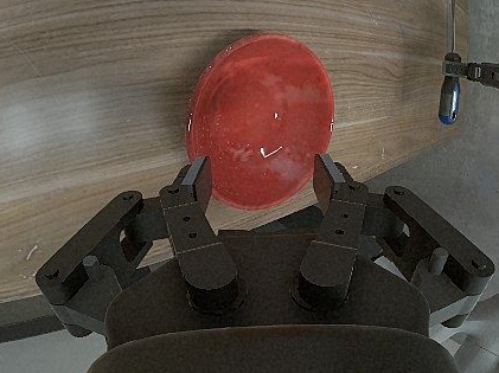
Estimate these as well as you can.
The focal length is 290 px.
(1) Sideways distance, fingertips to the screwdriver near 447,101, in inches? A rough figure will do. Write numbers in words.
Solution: Eleven inches right
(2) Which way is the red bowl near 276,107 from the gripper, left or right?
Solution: Right
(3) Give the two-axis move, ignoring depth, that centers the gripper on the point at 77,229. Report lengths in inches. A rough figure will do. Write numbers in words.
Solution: Seven inches left and three inches down
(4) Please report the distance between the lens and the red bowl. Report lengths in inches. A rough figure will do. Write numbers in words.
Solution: Twelve inches
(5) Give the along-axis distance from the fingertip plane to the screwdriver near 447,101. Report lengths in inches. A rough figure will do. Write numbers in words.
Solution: Nine inches
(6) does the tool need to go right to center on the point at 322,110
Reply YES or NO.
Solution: YES
